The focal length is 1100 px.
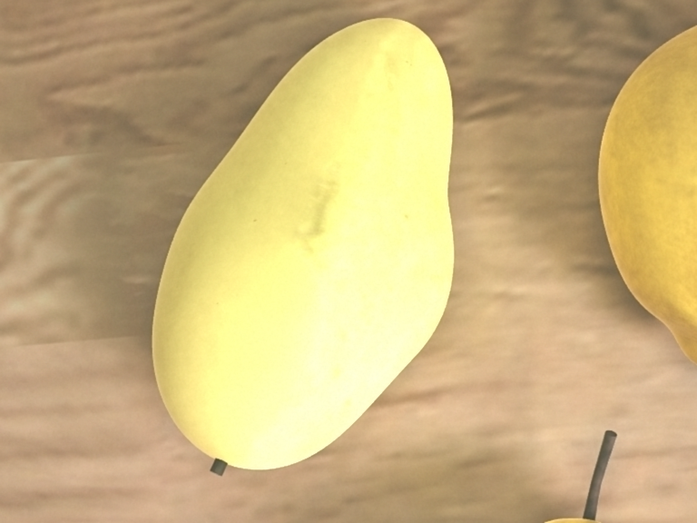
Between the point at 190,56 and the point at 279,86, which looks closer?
the point at 279,86

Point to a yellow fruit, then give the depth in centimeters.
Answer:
(309,324), 22.3 centimeters

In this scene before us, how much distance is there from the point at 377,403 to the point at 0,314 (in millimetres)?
104

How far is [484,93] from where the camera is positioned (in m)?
0.286

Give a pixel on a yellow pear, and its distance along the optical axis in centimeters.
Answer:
(600, 473), 24.5 centimeters

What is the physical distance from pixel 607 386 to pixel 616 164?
0.204ft

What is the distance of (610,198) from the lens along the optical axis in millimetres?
240

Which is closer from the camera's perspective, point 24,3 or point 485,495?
point 485,495

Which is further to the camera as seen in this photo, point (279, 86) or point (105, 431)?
point (105, 431)

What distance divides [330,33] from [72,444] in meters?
0.128

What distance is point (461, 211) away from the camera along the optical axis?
0.926 ft

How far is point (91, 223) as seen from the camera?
29.4 cm

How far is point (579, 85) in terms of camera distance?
0.284m

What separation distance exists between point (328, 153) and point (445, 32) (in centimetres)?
7.5

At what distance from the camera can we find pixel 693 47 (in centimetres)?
22.9

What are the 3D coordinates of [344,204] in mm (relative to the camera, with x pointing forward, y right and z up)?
(227, -1, 12)

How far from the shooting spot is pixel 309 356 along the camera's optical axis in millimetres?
223

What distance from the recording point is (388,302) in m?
0.227

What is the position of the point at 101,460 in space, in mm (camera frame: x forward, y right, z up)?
(283, -64, -51)
